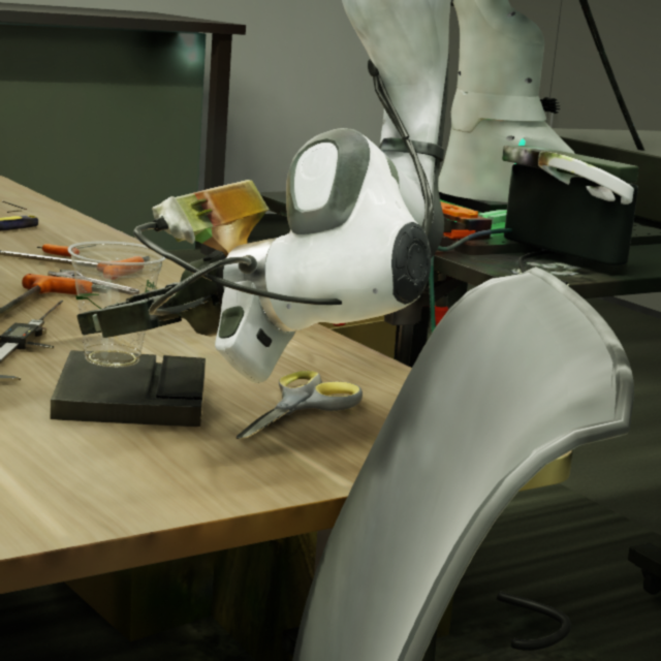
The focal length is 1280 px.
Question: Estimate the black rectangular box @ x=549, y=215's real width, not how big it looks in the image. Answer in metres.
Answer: About 0.12 metres across.

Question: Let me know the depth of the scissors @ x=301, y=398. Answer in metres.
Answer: Around 1.34 metres.

